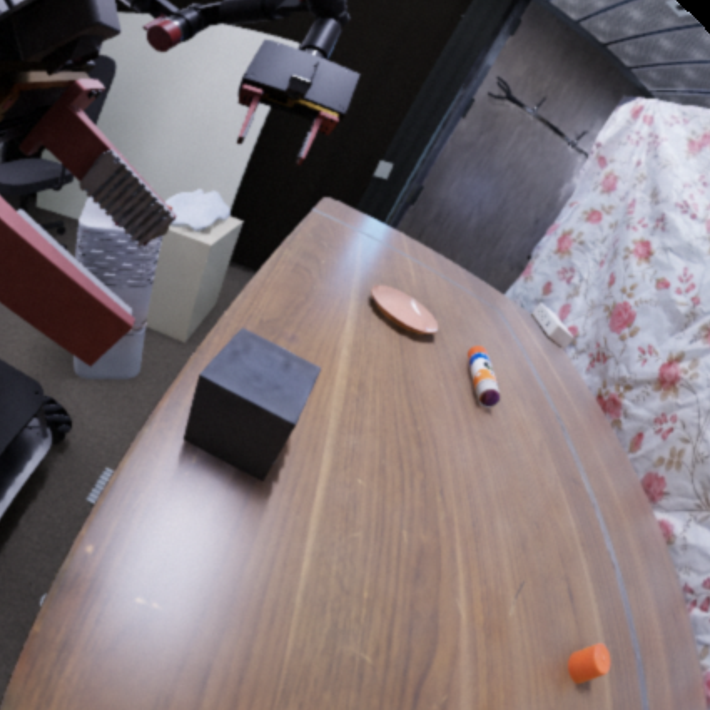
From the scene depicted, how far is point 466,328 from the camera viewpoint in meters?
0.58

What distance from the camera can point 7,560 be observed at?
53.6 centimetres

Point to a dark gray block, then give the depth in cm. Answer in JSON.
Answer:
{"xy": [238, 425], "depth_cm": 17.5}

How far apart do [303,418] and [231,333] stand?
0.311 ft

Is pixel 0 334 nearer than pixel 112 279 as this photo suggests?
No

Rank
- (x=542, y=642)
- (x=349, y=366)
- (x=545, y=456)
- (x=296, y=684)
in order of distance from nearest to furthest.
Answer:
(x=296, y=684) → (x=542, y=642) → (x=349, y=366) → (x=545, y=456)

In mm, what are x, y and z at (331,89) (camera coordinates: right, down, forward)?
(-20, -353, 407)

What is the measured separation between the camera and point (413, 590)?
0.18 m

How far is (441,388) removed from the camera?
0.38 metres

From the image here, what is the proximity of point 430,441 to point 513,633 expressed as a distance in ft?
0.55

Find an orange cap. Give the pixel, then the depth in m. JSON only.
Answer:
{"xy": [595, 667], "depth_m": 0.156}

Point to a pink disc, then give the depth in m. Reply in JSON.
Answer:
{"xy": [420, 316], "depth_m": 0.498}

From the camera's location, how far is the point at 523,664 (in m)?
0.17

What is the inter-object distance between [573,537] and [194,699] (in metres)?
0.36

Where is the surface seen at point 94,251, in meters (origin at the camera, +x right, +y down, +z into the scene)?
(-0.732, -0.324, 0.857)

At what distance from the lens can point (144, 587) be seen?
118 mm

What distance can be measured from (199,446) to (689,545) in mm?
708

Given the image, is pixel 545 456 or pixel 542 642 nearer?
pixel 542 642

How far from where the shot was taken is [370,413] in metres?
0.29

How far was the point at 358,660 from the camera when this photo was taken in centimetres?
13.6
